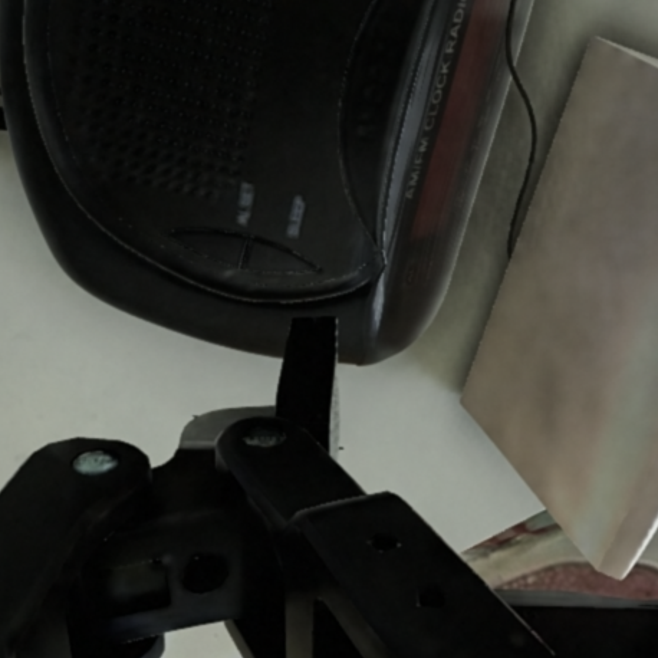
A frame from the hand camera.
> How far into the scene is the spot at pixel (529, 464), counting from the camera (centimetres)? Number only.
26.3
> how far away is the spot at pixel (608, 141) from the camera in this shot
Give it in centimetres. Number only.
24.6
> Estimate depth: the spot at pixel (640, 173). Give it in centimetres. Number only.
23.6
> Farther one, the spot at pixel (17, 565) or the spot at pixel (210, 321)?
spot at pixel (210, 321)
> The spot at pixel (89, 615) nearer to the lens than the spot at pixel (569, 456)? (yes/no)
yes
